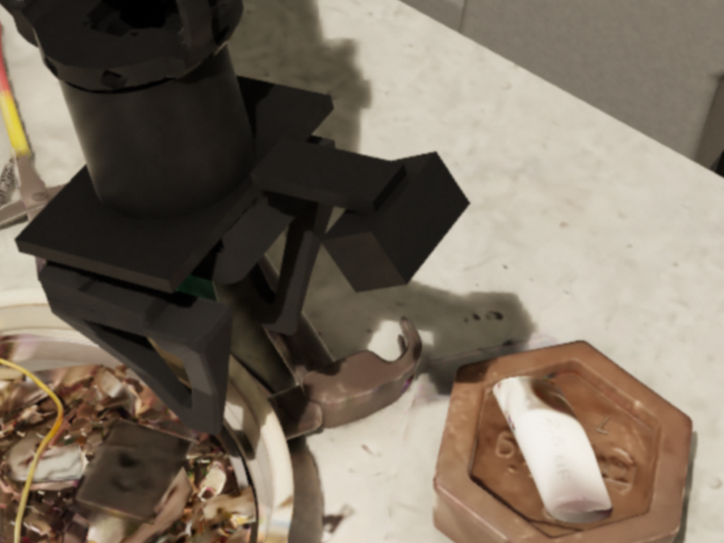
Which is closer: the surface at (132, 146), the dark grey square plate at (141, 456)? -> The surface at (132, 146)
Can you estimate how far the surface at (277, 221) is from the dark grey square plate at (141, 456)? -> Approximately 6.4 inches
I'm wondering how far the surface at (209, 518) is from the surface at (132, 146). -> Approximately 7.6 inches
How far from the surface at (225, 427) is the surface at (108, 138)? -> Approximately 8.1 inches
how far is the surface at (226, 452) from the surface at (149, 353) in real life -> Approximately 4.6 inches
